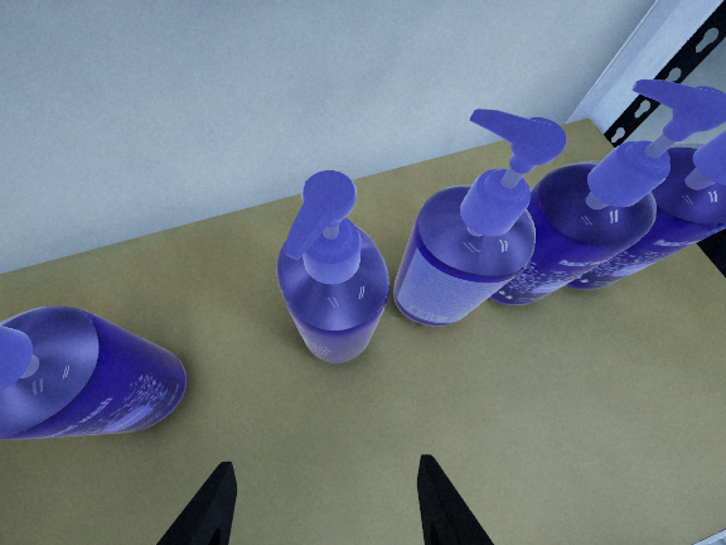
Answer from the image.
[request] Say the depth of the purple pump bottle at pixel [59, 379].
[reply] 158 millimetres
[request] Say the depth of pixel [569, 454].
[reply] 290 millimetres
[request] Say the depth of pixel [333, 177].
[reply] 135 millimetres
[request] Say the depth of pixel [164, 386].
[reply] 242 millimetres
[request] Say the depth of pixel [703, 30].
[reply] 342 millimetres
[request] Say the depth of pixel [303, 473].
[reply] 268 millimetres
[request] Measure how far the purple pump bottle at pixel [59, 379] and pixel [289, 218] are from each other.
[reply] 242 millimetres
